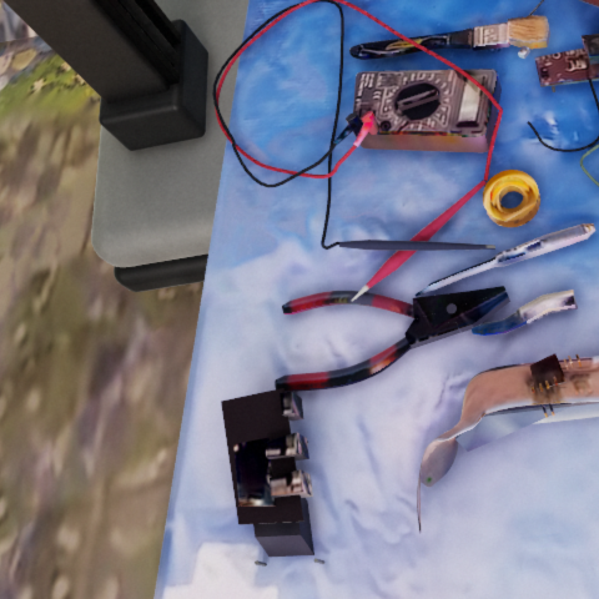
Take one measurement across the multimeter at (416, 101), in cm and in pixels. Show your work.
True span ≈ 6.8 cm
Edges: (415, 150), (418, 70)
Span in the image = √((418 − 415)² + (150 − 70)²) = 80 px
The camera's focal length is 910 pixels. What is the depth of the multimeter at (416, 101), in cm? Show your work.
Distance = focal length × true span / span in the image = 910 × 6.8 / 80 = 77.3 cm
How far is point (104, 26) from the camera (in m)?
1.147
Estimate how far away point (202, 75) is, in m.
1.361
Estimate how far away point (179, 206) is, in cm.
130.9
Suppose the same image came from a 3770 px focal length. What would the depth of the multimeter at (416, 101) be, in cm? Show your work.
Distance = focal length × true span / span in the image = 3770 × 6.8 / 80 = 320.4 cm
